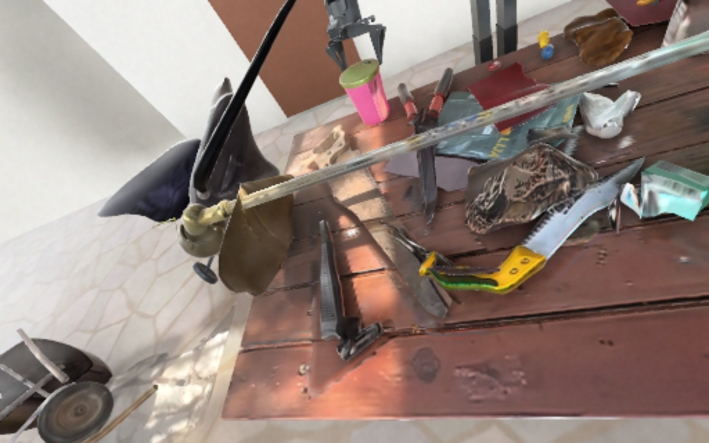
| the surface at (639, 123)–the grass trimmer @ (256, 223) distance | 71.2 centimetres |
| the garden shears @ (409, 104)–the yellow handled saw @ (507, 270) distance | 46.9 centimetres |
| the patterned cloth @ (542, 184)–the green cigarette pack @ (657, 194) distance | 12.2 centimetres |
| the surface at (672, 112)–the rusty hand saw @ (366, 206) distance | 52.8 centimetres |
